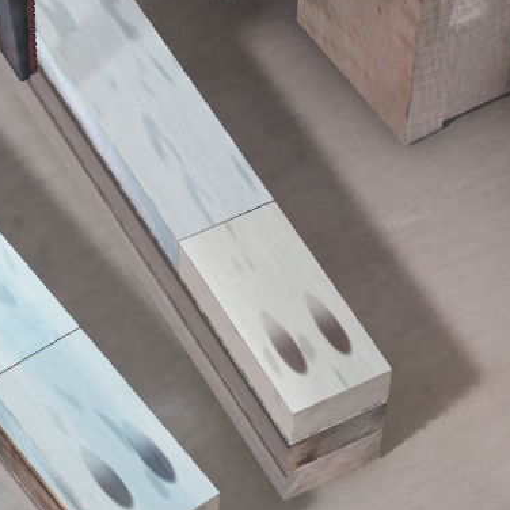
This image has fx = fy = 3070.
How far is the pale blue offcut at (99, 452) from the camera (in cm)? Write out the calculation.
True size ≈ 4.7 cm
Edges: (53, 490), (151, 411)
Size in the image = √((151 - 53)² + (490 - 411)²) = 126 px
Depth = focal length · true size / size in the image = 3070 · 4.7 / 126 = 114.5 cm
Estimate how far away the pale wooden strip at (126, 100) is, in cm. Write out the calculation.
True size ≈ 4.6 cm
Edges: (85, 130), (178, 65)
Size in the image = √((178 - 85)² + (130 - 65)²) = 113 px
Depth = focal length · true size / size in the image = 3070 · 4.6 / 113 = 125.0 cm
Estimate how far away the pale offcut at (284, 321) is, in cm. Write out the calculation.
True size ≈ 9.2 cm
Edges: (220, 224), (348, 416)
Size in the image = √((348 - 220)² + (416 - 224)²) = 231 px
Depth = focal length · true size / size in the image = 3070 · 9.2 / 231 = 122.3 cm
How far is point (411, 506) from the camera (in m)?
1.18
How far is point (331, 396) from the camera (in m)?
1.14
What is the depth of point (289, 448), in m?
1.15
